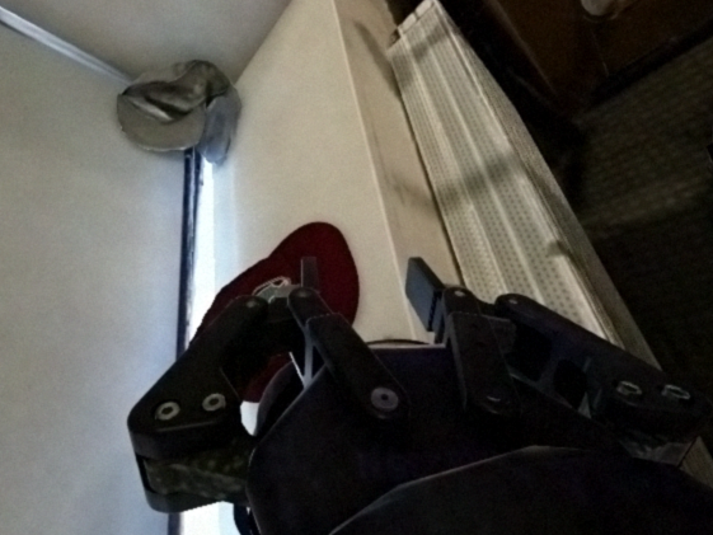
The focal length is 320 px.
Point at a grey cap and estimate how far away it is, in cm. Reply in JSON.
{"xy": [167, 95], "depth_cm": 76.1}
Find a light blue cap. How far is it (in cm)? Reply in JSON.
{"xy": [219, 145], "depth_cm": 70.0}
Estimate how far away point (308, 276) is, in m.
0.142
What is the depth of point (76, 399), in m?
0.414
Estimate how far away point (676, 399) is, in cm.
7.8
